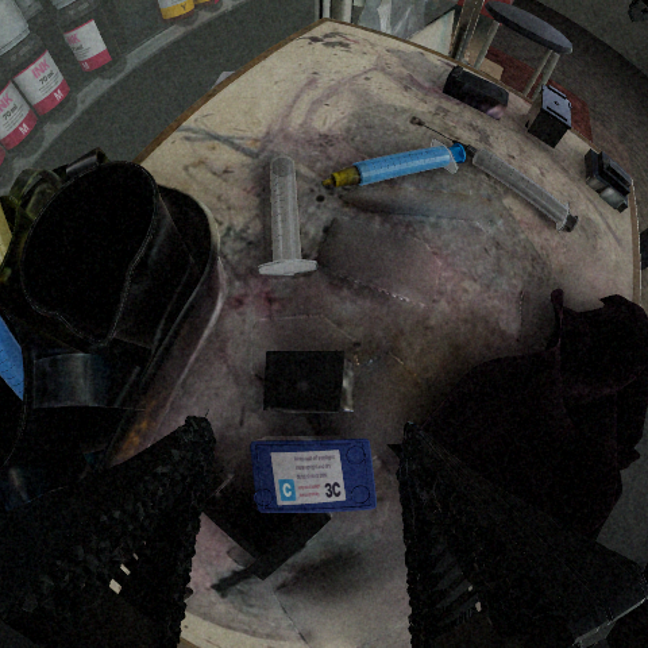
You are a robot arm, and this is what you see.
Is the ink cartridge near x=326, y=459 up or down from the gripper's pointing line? To aim directly at the ink cartridge near x=326, y=459, the end effector must shift, in its own frame, down.
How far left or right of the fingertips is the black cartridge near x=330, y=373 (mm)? 8 millimeters to the right, more or less.
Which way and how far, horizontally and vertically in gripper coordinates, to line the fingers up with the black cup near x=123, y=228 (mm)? Aligning the claw with the black cup near x=123, y=228 in the tool frame takes 92 millimeters to the left and 55 millimeters up.
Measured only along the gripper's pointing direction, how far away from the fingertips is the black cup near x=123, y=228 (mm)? Estimated 70 millimeters.
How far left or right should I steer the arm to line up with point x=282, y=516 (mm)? 12 millimeters to the left, approximately.
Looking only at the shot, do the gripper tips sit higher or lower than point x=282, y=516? In the shot, the gripper tips appear higher than point x=282, y=516.
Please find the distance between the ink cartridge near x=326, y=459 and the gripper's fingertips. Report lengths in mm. The fingertips are 20 millimeters from the ink cartridge near x=326, y=459.
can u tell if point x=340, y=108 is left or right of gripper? I'd say right.
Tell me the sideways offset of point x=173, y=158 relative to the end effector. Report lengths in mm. 102 millimeters to the left to line up with point x=173, y=158.
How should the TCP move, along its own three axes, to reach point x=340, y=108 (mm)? The hand-frame displacement from the fingertips to point x=340, y=108 is 19 millimeters to the right, 129 millimeters up and 194 millimeters forward.
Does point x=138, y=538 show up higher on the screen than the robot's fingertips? No.
